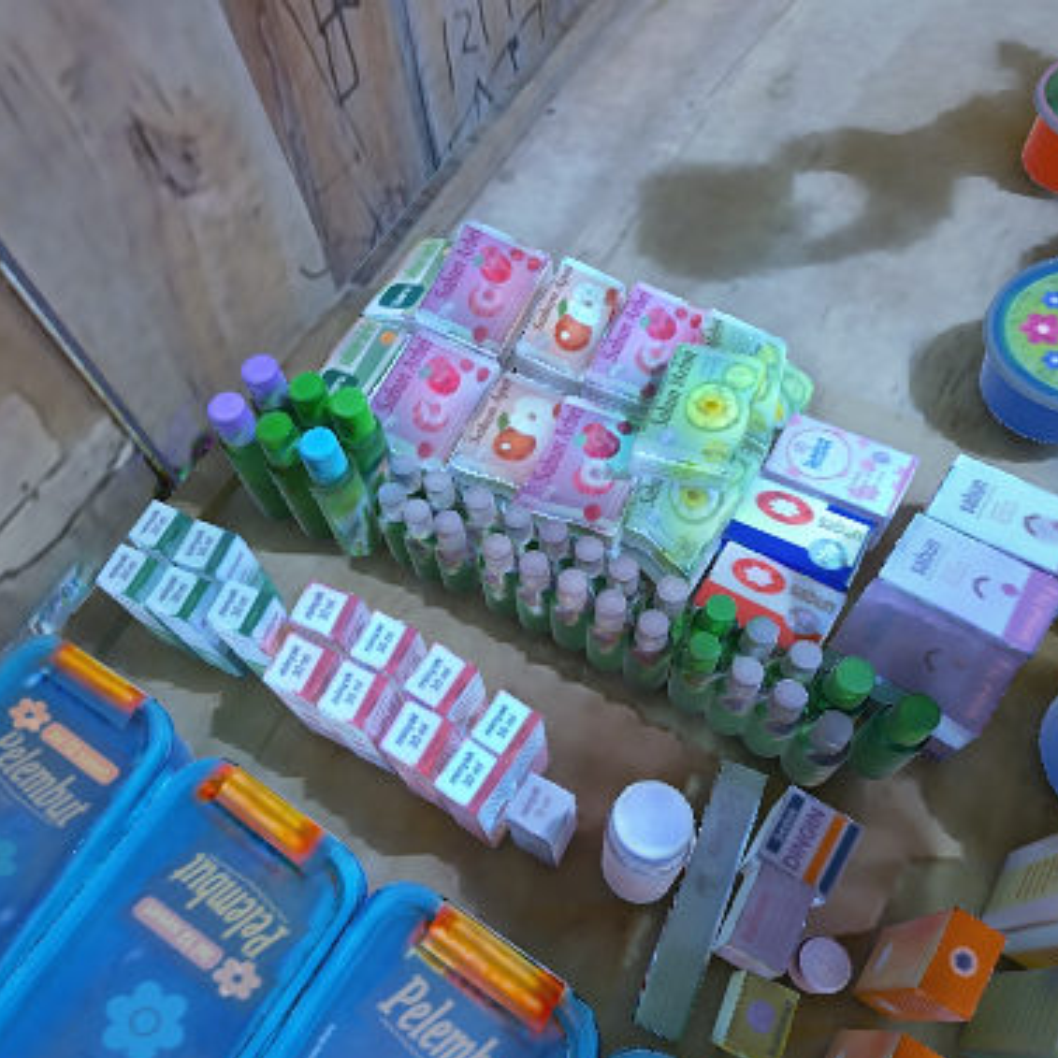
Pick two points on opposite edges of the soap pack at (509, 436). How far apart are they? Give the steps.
True size ≈ 5.0 cm
Opposite edges: (476, 418), (541, 454)
Size in pixels = sqrt((541 - 476)^2 + (454 - 418)^2) = 74 px
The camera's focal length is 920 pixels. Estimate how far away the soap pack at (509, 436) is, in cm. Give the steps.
Distance = focal length * true size / size in pixels = 920 * 5.0 / 74 = 62.2 cm
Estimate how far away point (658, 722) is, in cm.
54.0
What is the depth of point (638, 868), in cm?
40.2
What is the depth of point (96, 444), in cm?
60.5
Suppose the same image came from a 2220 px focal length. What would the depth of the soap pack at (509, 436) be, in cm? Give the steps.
Distance = focal length * true size / size in pixels = 2220 * 5.0 / 74 = 150.0 cm
